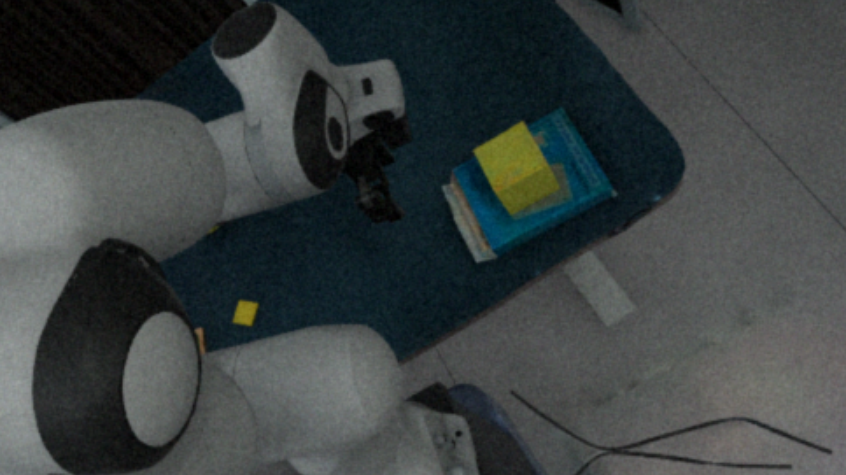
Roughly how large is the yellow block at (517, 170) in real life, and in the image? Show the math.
Physical size ≈ 9.5 cm
Edge pixels: (497, 135), (534, 201)
Apparent size = √((534 - 497)² + (201 - 135)²) = 76 px
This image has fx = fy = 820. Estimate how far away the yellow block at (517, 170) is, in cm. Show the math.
Distance = focal length × physical size / apparent size = 820 × 9.5 / 76 = 102.5 cm
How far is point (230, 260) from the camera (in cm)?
127.1
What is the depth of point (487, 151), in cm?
101.3
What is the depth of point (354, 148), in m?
0.874
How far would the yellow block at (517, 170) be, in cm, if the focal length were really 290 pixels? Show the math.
Distance = focal length × physical size / apparent size = 290 × 9.5 / 76 = 36.2 cm
